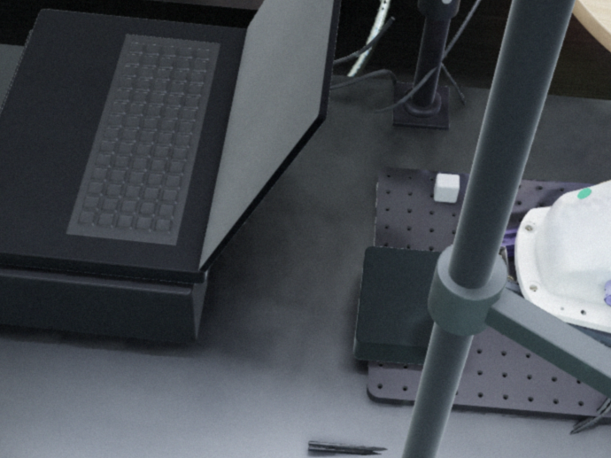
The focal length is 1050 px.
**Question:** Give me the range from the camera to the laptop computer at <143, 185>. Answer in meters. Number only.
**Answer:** 1.075

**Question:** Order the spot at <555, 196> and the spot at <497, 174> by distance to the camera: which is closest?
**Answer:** spot at <497, 174>

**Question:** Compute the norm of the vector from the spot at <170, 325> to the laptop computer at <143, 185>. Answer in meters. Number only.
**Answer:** 0.145

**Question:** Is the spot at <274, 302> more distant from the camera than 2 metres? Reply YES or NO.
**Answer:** NO

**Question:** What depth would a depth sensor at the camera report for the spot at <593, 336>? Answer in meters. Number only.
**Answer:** 1.084

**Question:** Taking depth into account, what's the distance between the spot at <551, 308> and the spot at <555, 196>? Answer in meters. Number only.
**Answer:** 0.187

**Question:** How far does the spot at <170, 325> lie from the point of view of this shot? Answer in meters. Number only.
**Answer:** 1.070

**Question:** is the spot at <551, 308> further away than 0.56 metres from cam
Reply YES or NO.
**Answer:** YES

